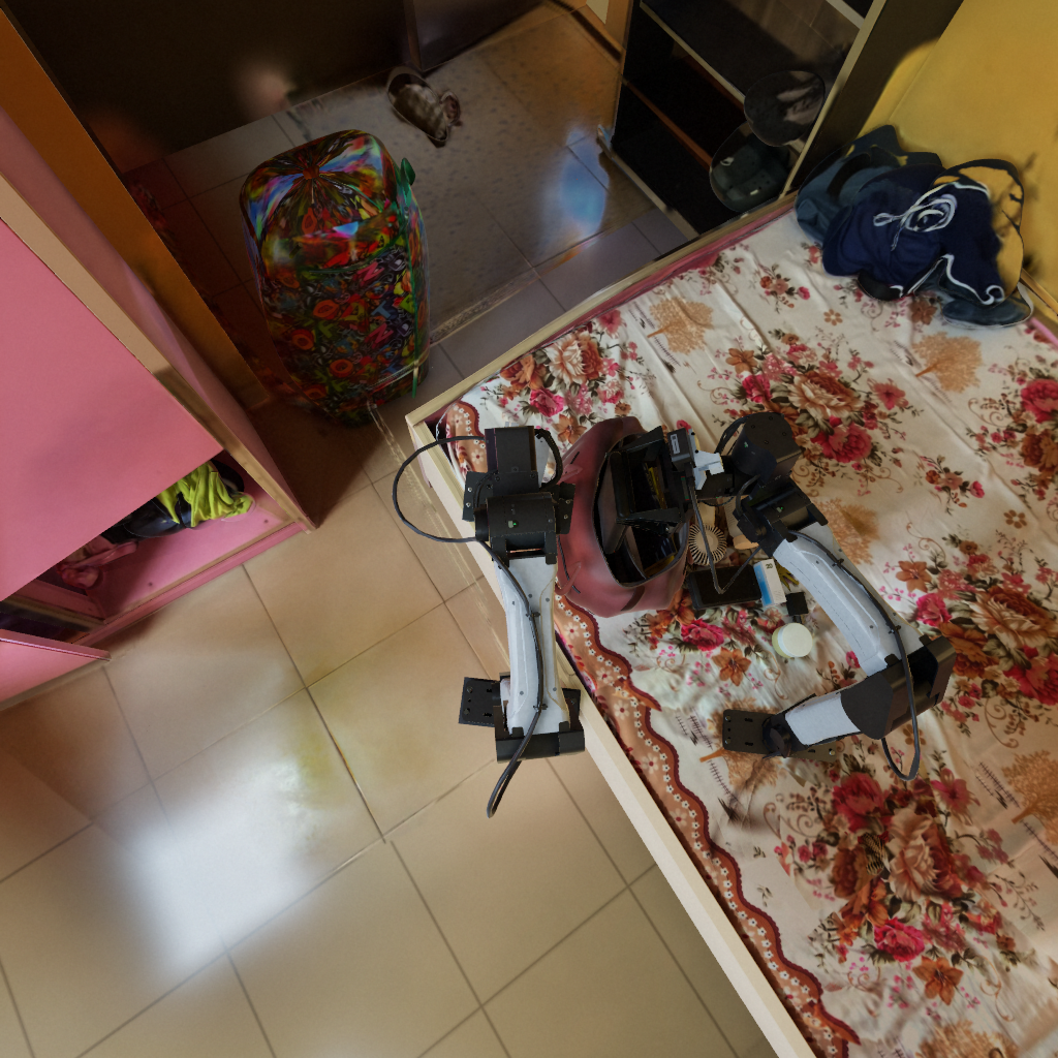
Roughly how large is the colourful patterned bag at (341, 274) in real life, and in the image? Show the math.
Actual span ≈ 65.1 cm
Endpoints: (317, 138), (367, 412)
Apparent span = √((367 - 317)² + (412 - 138)²) = 279 px
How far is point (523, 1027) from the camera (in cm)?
122.8
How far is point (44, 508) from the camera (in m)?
0.898
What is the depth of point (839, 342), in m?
1.330
